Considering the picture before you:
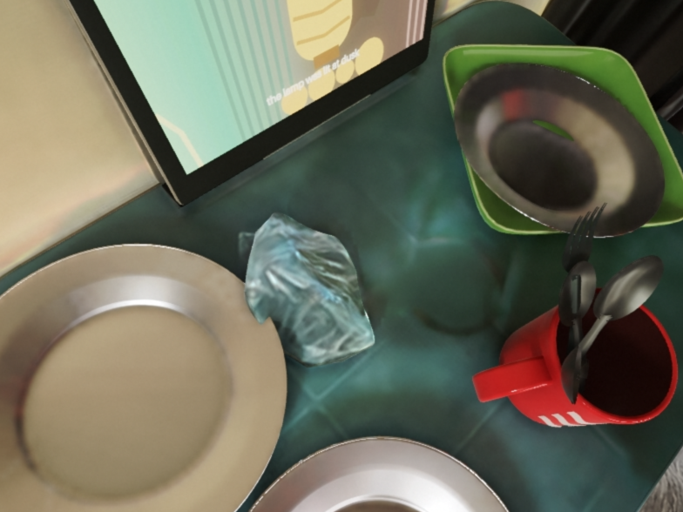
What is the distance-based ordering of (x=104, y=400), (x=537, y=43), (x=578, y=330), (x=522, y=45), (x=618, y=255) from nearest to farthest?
(x=578, y=330) < (x=104, y=400) < (x=618, y=255) < (x=522, y=45) < (x=537, y=43)

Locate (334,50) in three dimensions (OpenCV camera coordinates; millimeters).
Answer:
(-4, -159, 351)

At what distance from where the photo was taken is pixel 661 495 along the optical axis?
3.112ft

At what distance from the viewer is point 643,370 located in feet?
0.944

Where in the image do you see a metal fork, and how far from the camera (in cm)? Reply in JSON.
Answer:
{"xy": [576, 257], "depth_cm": 25.7}

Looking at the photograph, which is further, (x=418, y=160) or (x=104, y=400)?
(x=418, y=160)

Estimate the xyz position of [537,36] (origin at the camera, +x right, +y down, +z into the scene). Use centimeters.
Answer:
(23.0, -25.6, 51.5)

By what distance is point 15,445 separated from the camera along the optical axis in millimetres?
288

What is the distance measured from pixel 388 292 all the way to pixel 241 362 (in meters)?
0.129

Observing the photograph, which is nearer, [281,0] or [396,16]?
[281,0]

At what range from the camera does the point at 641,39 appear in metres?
0.641

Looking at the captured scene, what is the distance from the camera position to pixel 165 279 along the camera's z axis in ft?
1.102

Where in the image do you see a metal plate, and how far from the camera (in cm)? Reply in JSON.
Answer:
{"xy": [43, 471], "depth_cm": 28.6}

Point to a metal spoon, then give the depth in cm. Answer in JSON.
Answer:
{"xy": [571, 382], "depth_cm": 21.5}

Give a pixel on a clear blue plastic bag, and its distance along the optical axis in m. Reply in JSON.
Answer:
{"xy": [296, 285], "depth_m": 0.328}

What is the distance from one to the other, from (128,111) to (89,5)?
0.058 meters

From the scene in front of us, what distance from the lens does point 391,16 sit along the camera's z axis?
0.368 metres

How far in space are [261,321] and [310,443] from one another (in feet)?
0.311

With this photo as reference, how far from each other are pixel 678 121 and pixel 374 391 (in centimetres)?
74.6

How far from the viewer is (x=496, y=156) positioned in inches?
16.55

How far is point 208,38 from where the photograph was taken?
27.9 cm
